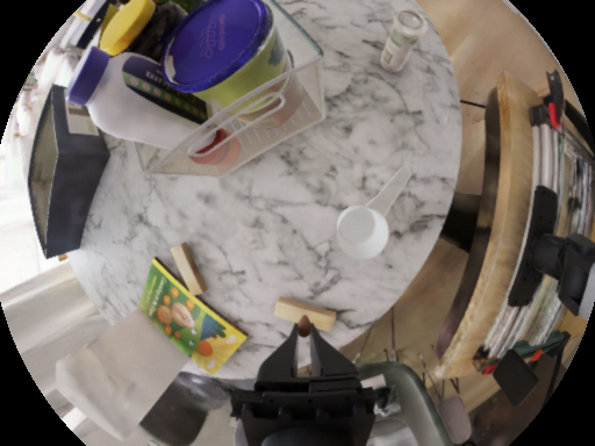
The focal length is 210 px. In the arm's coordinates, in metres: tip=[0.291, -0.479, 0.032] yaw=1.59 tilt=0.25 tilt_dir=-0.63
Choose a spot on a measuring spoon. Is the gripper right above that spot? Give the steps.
Measuring spoon: at (361, 244)
Spot straight below the gripper: (312, 290)
Offset right in the picture ≈ 0.055 m
Offset up in the picture ≈ 0.063 m
Picture right, in the arm's axes = (cos(yaw), sin(yaw)) = (cos(1.59), sin(1.59)) = (-0.019, 1.000)
Picture up, in the arm's axes = (-sin(yaw), cos(yaw)) = (-1.000, -0.019)
Move = offset right * picture right + offset up * picture up = 0.055 * (-0.019, 1.000) + 0.063 * (-1.000, -0.019) = (-0.064, 0.054) m
New position = tip + move = (0.291, -0.479) + (-0.064, 0.054) = (0.227, -0.425) m
Length of the move = sqrt((-0.064)^2 + 0.054^2) = 0.084 m
Lined up (within 0.02 m)? 0.084 >= 0.02, so no
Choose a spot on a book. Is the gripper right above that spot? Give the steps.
Book: at (162, 294)
Spot straight below the gripper: (312, 290)
Offset right in the picture ≈ -0.245 m
Offset up in the picture ≈ -0.039 m
Picture right, in the arm's axes = (cos(yaw), sin(yaw)) = (cos(1.59), sin(1.59)) = (-0.019, 1.000)
Picture up, in the arm's axes = (-sin(yaw), cos(yaw)) = (-1.000, -0.019)
Move = offset right * picture right + offset up * picture up = -0.245 * (-0.019, 1.000) + (-0.039) * (-1.000, -0.019) = (0.044, -0.244) m
New position = tip + move = (0.291, -0.479) + (0.044, -0.244) = (0.335, -0.723) m
Length of the move = sqrt(0.044^2 + (-0.244)^2) = 0.248 m
Lined up (within 0.02 m)? 0.248 >= 0.02, so no
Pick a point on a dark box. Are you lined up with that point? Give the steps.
Dark box: at (70, 159)
Spot straight below the gripper: (312, 290)
Offset right in the picture ≈ -0.380 m
Offset up in the picture ≈ 0.197 m
Picture right, in the arm's axes = (cos(yaw), sin(yaw)) = (cos(1.59), sin(1.59)) = (-0.019, 1.000)
Picture up, in the arm's axes = (-sin(yaw), cos(yaw)) = (-1.000, -0.019)
Move = offset right * picture right + offset up * picture up = -0.380 * (-0.019, 1.000) + 0.197 * (-1.000, -0.019) = (-0.190, -0.384) m
New position = tip + move = (0.291, -0.479) + (-0.190, -0.384) = (0.101, -0.863) m
Length of the move = sqrt((-0.190)^2 + (-0.384)^2) = 0.428 m
Lined up (within 0.02 m)? 0.428 >= 0.02, so no
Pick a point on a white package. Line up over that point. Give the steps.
White package: at (117, 365)
Spot straight below the gripper: (312, 290)
Offset right in the picture ≈ -0.280 m
Offset up in the picture ≈ -0.122 m
Picture right, in the arm's axes = (cos(yaw), sin(yaw)) = (cos(1.59), sin(1.59)) = (-0.019, 1.000)
Picture up, in the arm's axes = (-sin(yaw), cos(yaw)) = (-1.000, -0.019)
Move = offset right * picture right + offset up * picture up = -0.280 * (-0.019, 1.000) + (-0.122) * (-1.000, -0.019) = (0.127, -0.278) m
New position = tip + move = (0.291, -0.479) + (0.127, -0.278) = (0.418, -0.757) m
Length of the move = sqrt(0.127^2 + (-0.278)^2) = 0.306 m
Lined up before the move (within 0.02 m)? 0.306 >= 0.02, so no
